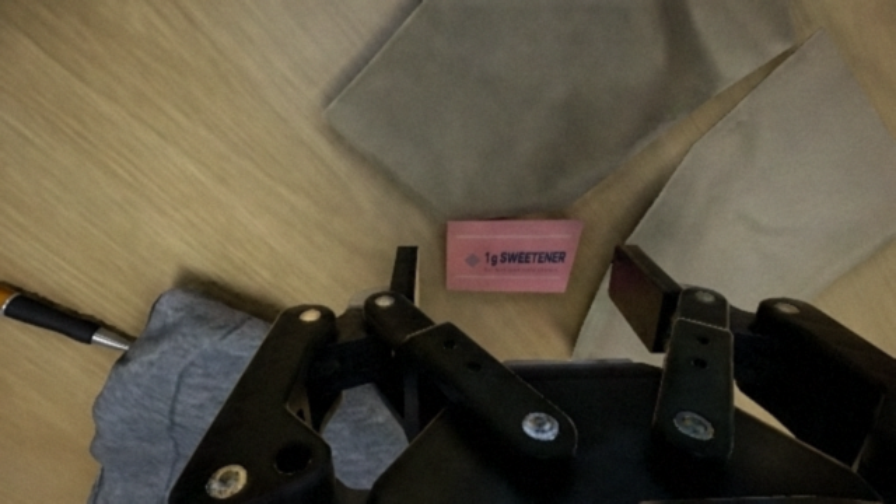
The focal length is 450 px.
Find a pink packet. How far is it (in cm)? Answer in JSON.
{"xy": [539, 256], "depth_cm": 19.8}
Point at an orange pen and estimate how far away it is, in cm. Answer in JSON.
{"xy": [77, 328], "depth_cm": 20.2}
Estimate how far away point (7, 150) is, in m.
0.179
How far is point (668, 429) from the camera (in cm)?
7.5
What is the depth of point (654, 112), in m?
0.180
